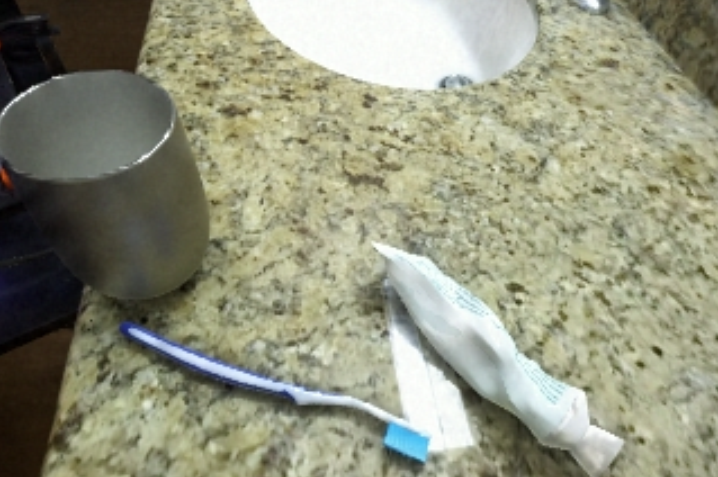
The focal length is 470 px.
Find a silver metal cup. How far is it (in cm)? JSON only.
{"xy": [111, 192], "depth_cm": 20.5}
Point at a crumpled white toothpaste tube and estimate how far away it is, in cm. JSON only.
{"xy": [464, 343], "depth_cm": 26.2}
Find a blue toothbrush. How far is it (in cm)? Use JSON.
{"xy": [399, 433], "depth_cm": 24.1}
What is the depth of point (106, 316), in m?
0.278
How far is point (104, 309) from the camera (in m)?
0.281
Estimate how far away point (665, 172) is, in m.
0.396
